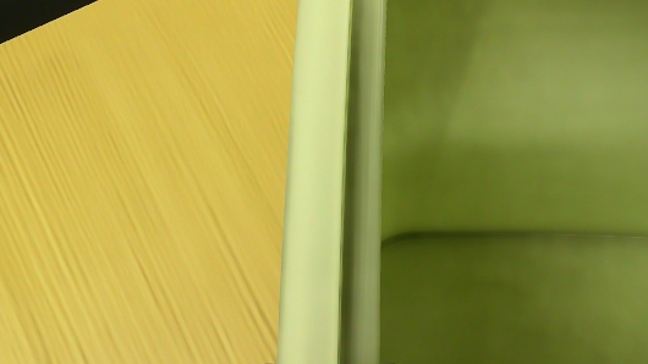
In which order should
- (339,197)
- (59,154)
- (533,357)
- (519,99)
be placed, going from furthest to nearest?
1. (59,154)
2. (533,357)
3. (519,99)
4. (339,197)

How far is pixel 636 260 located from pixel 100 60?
0.304 m

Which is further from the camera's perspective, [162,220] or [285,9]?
[285,9]

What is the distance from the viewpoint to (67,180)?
44.1 cm

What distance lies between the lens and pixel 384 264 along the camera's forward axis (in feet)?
1.271

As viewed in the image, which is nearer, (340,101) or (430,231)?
(340,101)

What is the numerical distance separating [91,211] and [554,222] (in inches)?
9.37

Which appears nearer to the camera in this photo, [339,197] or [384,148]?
[339,197]

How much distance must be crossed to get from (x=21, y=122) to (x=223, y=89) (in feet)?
0.367

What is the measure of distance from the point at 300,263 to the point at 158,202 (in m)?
0.347

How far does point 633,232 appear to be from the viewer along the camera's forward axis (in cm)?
38.6

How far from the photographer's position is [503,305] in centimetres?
38.1

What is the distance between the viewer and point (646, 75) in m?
0.240

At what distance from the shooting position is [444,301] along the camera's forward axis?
1.252 ft

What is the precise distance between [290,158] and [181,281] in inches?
13.00

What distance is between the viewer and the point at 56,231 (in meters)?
0.432

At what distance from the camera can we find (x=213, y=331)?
415 mm

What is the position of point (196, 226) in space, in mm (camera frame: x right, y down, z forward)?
(-68, 24, 432)

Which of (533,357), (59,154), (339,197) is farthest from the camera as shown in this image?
(59,154)

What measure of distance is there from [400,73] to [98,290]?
0.255m

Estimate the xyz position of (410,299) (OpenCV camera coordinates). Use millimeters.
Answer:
(40, 55, 382)

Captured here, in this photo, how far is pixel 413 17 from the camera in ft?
0.654

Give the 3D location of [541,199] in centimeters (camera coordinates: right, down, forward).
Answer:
(9.2, 0.8, 34.6)
